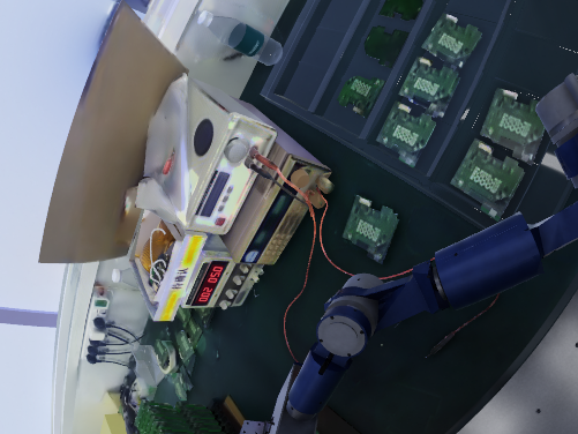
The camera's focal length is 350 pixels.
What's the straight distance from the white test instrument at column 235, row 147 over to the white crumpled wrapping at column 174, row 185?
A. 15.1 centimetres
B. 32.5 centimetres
A.
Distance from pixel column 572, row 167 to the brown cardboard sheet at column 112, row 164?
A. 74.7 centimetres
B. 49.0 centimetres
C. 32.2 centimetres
A.
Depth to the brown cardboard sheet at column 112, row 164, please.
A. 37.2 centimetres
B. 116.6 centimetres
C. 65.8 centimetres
C.
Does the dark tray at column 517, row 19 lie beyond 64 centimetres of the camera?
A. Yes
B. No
B.
